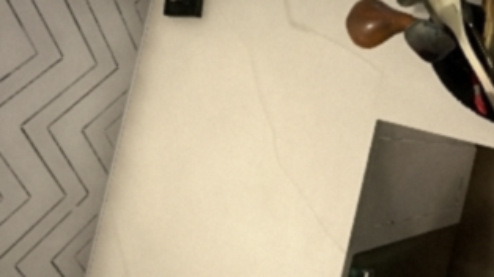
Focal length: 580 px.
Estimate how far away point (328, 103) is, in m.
1.096
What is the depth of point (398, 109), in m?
1.019
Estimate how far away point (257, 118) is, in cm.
117.8
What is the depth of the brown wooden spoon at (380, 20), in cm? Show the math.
Real span ≈ 7.1 cm
Edges: (367, 48), (388, 4)
Apparent span = √((388 − 367)² + (48 − 4)²) = 49 px
Depth = focal length × real span ÷ apparent span = 580 × 7.1 ÷ 49 = 84.0 cm
